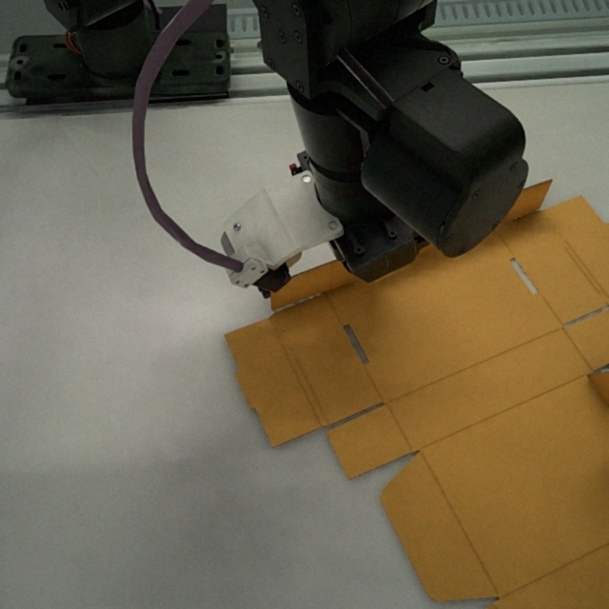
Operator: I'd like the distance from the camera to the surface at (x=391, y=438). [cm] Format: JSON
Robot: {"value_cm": 48.4}
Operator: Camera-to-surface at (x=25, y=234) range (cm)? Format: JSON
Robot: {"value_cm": 57.8}
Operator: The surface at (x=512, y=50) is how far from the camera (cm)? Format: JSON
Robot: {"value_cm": 67.8}
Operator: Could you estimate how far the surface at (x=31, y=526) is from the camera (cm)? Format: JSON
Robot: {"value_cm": 46.2}
